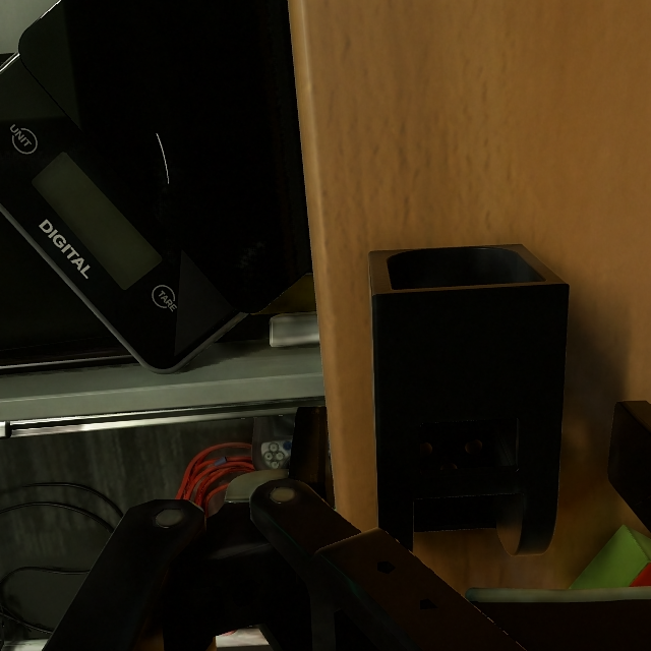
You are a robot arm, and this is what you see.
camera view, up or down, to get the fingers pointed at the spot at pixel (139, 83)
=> Up.
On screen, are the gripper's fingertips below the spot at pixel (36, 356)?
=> Yes.
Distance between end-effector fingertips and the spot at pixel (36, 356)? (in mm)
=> Approximately 252 mm.
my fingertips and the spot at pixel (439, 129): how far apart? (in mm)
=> Approximately 78 mm.
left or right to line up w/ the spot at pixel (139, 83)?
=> Left.
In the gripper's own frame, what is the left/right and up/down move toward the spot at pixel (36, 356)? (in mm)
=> 180 mm left; 43 mm down.
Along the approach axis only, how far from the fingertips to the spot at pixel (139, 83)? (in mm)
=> Approximately 145 mm.
